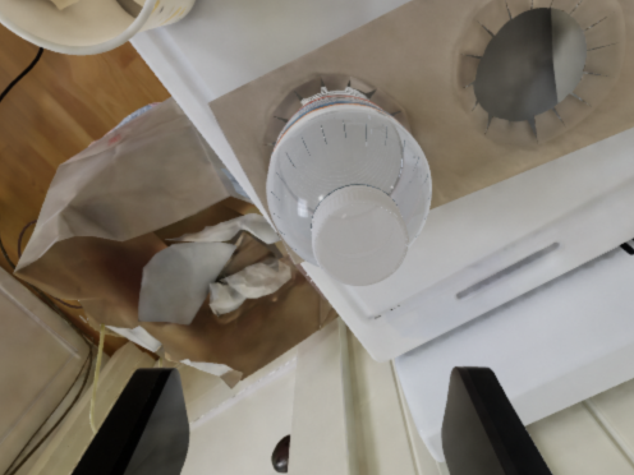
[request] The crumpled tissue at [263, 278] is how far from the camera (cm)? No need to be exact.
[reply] It's roughly 58cm from the lens.
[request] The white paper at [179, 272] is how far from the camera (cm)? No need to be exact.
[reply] It's roughly 54cm from the lens.
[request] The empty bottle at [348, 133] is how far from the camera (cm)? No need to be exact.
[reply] It's roughly 13cm from the lens.
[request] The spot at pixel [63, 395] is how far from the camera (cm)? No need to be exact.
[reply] It's roughly 133cm from the lens.
